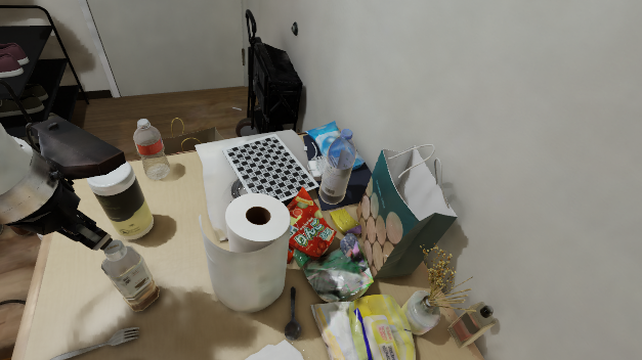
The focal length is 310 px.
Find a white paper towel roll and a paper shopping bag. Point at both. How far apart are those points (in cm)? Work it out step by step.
White paper towel roll: at (264, 219), depth: about 61.1 cm
Paper shopping bag: at (390, 239), depth: about 71.8 cm
Difference across the image: about 27.8 cm
Depth difference = 71.8 - 61.1 = 10.7 cm
Total distance = sqrt(difference across the image^2 + depth difference^2) = sqrt(27.8^2 + 10.7^2) = 29.8 cm
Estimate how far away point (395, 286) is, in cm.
79.8
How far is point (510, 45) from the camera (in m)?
0.55
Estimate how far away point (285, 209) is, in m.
0.59
